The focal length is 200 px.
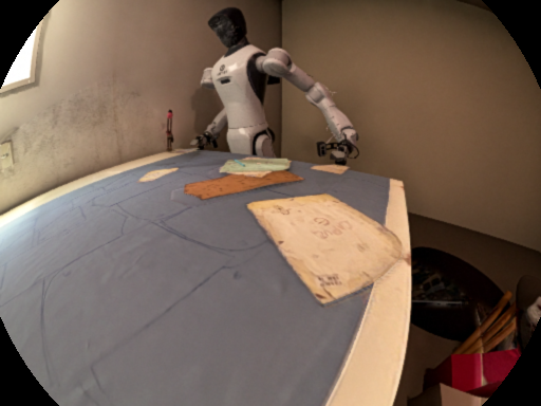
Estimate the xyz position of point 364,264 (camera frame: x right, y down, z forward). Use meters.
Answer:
(0.138, 0.091, 0.266)

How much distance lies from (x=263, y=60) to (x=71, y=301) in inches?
42.77

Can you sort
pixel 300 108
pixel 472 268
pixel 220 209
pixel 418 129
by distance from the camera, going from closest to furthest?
pixel 220 209
pixel 472 268
pixel 418 129
pixel 300 108

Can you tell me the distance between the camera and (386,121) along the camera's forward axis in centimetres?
190.3

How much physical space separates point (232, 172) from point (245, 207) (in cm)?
27.3

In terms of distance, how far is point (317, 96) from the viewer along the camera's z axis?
943 millimetres

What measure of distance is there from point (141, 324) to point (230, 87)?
1.040m

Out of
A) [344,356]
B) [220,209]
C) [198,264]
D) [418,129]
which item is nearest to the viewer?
[344,356]

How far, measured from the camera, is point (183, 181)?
622 mm

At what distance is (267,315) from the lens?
19.9 cm

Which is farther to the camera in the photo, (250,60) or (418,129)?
(418,129)

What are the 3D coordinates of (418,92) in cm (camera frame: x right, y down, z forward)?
(162.3, -120.7, 155.4)

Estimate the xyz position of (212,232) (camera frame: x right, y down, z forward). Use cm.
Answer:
(-10.4, 5.3, 35.3)

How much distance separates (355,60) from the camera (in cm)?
179.9

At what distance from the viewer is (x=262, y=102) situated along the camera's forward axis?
1018 mm

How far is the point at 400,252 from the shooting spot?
0.284 m

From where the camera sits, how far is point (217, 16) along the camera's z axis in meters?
0.682

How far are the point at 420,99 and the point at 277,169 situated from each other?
6.875 feet

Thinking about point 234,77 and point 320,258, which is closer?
point 320,258

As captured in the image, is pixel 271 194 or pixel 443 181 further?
pixel 443 181

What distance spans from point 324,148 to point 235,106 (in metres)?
0.520

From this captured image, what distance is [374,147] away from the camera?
2.095 metres

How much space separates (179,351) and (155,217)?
12.63 inches
